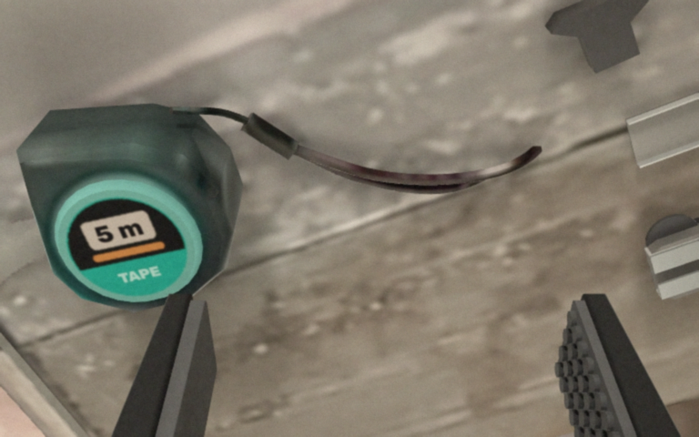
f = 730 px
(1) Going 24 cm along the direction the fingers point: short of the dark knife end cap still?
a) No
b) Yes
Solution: a
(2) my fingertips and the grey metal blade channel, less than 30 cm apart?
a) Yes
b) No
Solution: a
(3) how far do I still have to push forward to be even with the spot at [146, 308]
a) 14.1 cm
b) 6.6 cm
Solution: b
